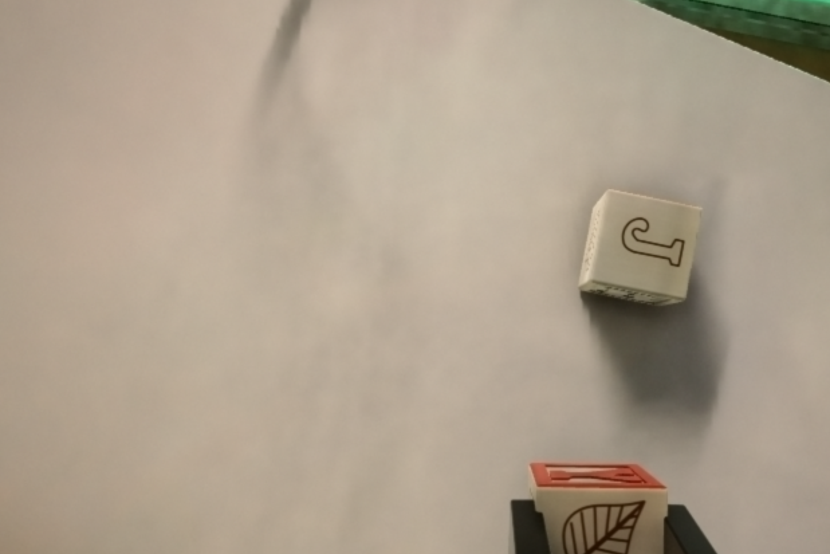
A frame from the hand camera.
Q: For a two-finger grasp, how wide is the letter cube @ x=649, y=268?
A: 3.7 centimeters
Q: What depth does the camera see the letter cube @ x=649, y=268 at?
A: 21.4 centimeters
